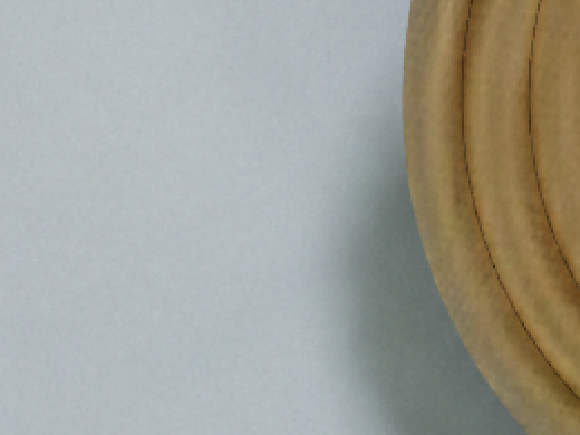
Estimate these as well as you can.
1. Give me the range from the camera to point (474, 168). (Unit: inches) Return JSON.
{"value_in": 4.9}
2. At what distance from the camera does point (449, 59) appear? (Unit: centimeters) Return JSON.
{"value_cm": 12.4}
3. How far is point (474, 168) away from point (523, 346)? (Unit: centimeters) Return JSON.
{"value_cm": 2.2}
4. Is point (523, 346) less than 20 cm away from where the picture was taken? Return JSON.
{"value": true}
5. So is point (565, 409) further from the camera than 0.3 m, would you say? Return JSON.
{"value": false}
